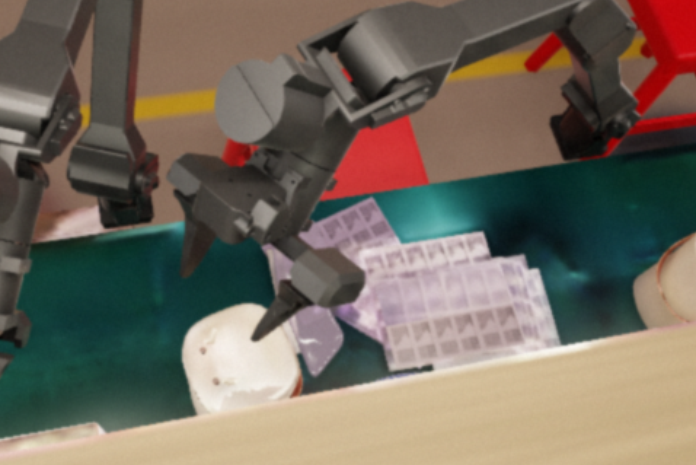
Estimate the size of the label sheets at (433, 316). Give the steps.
True size ≈ 16.4 cm
Endpoints: (385, 325), (512, 302)
Size in the image = √((512 − 385)² + (325 − 302)²) = 129 px
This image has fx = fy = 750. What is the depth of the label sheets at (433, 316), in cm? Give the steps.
Distance = focal length × true size ÷ size in the image = 750 × 16.4 ÷ 129 = 95.3 cm
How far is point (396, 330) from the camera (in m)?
0.896
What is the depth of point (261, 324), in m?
0.612
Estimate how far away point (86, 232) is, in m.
1.255
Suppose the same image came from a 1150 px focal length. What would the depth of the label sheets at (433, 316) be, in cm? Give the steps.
Distance = focal length × true size ÷ size in the image = 1150 × 16.4 ÷ 129 = 146.2 cm
